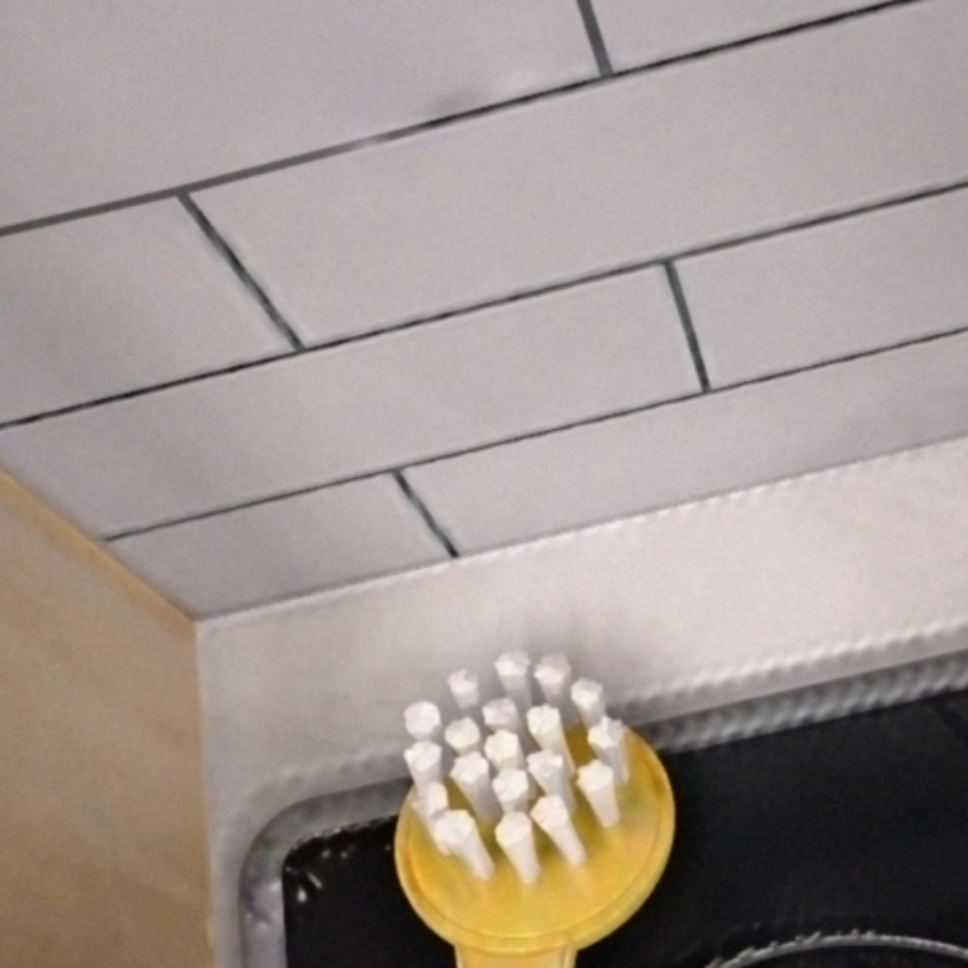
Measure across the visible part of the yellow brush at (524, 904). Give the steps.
Real size ≈ 3.3 cm
Edges: (412, 904), (642, 904)
Apparent size = 642 - 412 = 230 px
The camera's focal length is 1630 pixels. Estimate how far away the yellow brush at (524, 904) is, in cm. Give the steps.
Depth = focal length * real size / apparent size = 1630 * 3.3 / 230 = 23.4 cm
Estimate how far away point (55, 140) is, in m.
0.170
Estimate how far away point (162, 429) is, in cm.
22.4
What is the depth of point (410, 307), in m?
0.209
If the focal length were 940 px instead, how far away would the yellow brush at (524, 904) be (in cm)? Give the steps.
Depth = focal length * real size / apparent size = 940 * 3.3 / 230 = 13.5 cm
